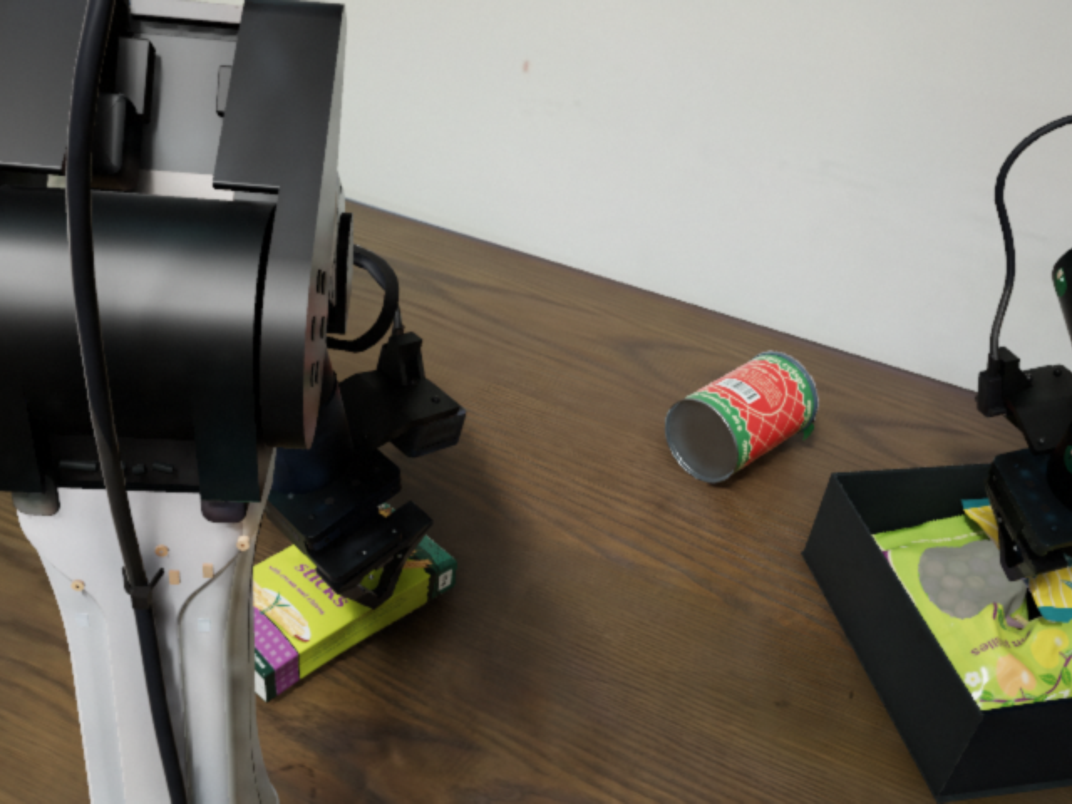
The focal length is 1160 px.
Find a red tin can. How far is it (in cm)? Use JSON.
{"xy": [741, 412], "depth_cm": 84.3}
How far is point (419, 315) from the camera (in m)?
1.02
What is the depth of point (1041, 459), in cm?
70.3
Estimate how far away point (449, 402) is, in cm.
68.6
